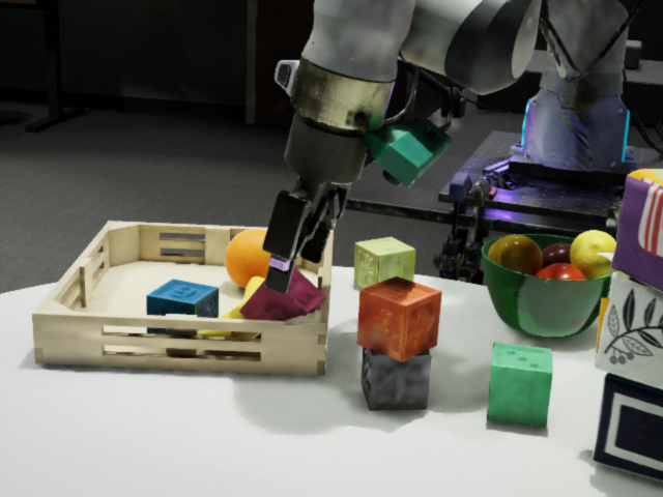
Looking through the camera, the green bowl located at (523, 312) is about 1.005 meters away.
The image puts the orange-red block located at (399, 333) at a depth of 0.837 meters.
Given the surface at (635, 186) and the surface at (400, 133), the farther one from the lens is the surface at (400, 133).
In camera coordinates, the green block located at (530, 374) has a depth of 0.834 meters.
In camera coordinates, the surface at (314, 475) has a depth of 0.762 meters.
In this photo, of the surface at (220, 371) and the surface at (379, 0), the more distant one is the surface at (220, 371).
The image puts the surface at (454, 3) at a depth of 0.856 meters.
